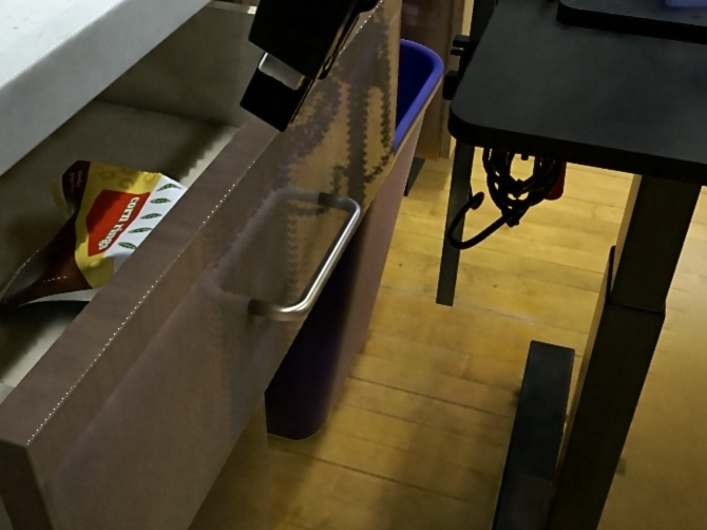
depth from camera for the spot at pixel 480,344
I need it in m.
1.49 meters
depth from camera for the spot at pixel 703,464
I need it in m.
1.30 meters
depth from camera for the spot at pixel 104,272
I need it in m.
0.48 meters
